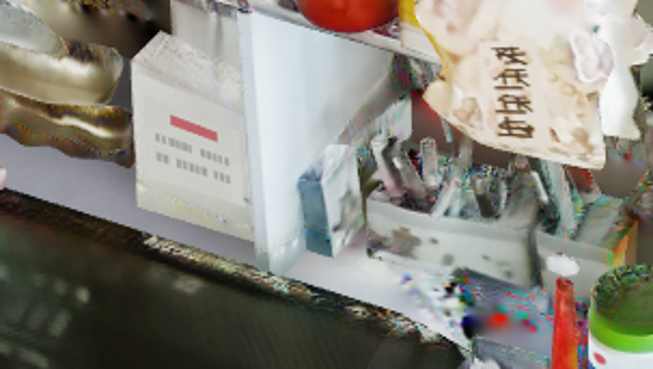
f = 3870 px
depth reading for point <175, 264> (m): 2.93
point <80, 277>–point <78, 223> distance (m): 0.06
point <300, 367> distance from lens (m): 2.84
